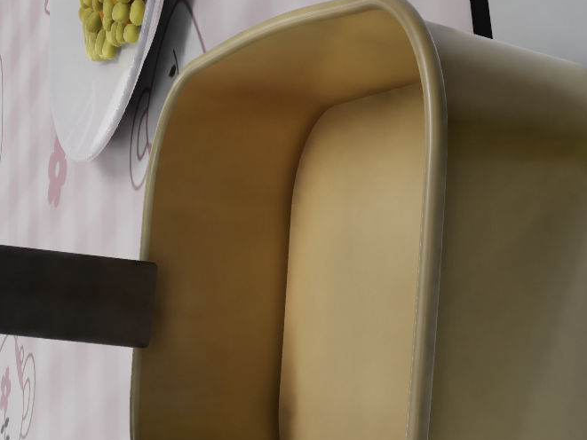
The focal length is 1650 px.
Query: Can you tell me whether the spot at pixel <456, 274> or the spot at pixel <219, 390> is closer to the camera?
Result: the spot at pixel <456, 274>
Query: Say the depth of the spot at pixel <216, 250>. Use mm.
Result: 440 mm
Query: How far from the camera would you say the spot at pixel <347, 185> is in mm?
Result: 412 mm
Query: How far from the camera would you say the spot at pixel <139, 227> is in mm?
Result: 602 mm
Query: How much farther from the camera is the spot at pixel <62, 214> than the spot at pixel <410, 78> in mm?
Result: 336 mm
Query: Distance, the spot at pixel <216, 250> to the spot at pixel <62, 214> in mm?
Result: 284 mm
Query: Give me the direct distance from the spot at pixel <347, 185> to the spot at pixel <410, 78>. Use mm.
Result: 44 mm
